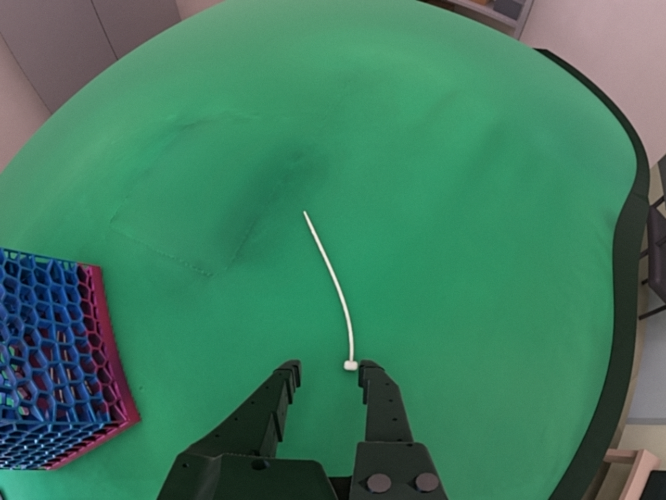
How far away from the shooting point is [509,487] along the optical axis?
0.434 ft

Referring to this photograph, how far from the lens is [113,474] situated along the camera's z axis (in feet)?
0.441

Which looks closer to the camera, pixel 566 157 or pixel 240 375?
pixel 240 375

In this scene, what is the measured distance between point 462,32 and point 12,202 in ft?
2.605

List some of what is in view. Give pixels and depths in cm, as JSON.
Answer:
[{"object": "blue mesh basket", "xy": [35, 314], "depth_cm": 11.6}]

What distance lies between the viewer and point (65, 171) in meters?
0.263

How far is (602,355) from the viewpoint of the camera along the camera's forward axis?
0.159 metres

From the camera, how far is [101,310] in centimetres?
18.3

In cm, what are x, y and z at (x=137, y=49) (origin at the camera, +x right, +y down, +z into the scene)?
(-38.7, -39.7, 40.4)

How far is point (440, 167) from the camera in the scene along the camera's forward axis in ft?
0.826

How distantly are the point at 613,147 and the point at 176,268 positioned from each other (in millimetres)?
586

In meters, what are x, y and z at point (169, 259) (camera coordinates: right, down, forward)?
(-0.130, 0.008, 0.212)

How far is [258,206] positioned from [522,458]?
0.910 feet

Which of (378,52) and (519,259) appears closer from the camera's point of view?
(519,259)

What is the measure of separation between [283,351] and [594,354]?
243mm

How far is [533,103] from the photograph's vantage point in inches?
12.34

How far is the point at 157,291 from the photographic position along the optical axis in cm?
20.0

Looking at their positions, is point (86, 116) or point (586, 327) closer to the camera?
point (586, 327)
